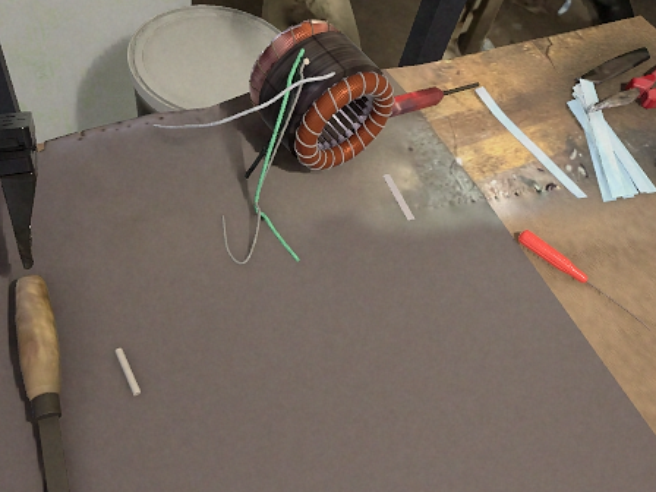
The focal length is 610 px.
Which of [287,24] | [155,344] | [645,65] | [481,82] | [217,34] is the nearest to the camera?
[155,344]

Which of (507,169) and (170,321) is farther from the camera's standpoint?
(507,169)

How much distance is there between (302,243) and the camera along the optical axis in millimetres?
539

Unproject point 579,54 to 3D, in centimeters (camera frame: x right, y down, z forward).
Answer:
(32.3, -24.6, 78.5)

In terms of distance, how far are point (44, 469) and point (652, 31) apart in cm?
90.0

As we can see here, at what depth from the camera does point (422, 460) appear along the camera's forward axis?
452 mm

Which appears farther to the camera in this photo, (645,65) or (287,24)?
(287,24)

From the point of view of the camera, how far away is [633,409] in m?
0.510

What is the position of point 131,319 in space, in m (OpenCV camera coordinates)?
(-0.149, 0.056, 0.470)

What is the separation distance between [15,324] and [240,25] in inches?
31.38

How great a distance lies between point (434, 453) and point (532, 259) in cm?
22.0

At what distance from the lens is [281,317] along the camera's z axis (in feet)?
1.625

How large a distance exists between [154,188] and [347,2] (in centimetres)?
117.6

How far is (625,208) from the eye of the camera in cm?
64.4

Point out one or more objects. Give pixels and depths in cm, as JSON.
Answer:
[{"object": "red handled pliers", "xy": [633, 85], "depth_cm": 74.2}, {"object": "pale flat strips", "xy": [628, 161], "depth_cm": 68.1}, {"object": "long white strip", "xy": [560, 172], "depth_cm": 65.5}]

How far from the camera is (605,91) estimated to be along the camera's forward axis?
75.3 centimetres

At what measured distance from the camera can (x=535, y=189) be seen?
634 mm

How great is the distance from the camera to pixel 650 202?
2.155ft
